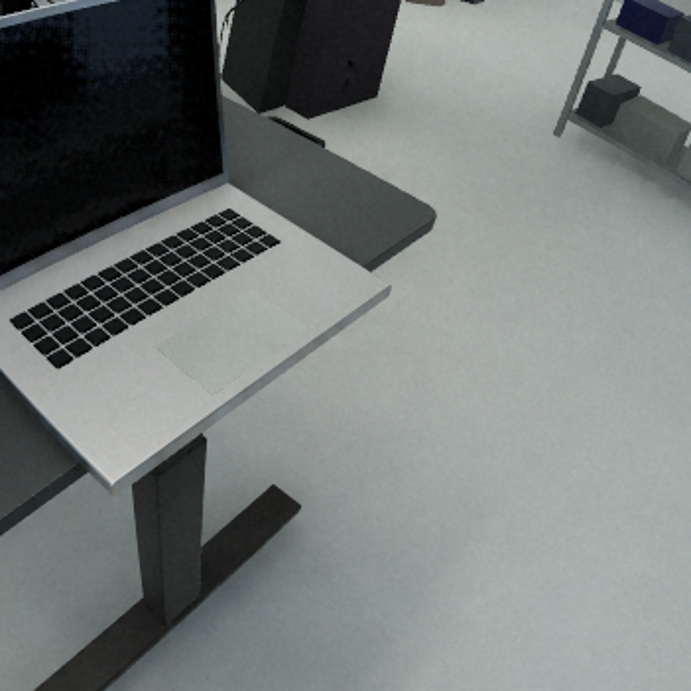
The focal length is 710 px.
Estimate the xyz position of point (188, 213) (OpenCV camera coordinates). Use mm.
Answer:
(-147, -123, 641)

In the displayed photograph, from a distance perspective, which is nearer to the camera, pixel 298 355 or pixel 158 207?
pixel 298 355

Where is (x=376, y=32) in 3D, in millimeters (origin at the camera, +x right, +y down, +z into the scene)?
(109, -1127, 2376)

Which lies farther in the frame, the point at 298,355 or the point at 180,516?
the point at 180,516

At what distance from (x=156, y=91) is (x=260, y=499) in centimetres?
81.8

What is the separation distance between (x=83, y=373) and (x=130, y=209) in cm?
18.6

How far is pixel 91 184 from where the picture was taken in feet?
1.832

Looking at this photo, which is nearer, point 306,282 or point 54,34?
point 54,34

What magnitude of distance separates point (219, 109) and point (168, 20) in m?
0.110

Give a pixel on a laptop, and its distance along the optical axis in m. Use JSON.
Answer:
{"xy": [138, 225], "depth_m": 0.615}

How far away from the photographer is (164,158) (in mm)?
613

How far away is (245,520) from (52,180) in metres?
0.797

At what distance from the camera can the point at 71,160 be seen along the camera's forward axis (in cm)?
53.4

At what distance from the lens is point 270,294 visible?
0.581 metres

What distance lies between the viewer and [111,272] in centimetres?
56.0

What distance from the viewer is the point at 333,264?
0.626 meters

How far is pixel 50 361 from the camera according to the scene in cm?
48.2

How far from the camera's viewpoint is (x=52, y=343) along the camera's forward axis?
19.39 inches
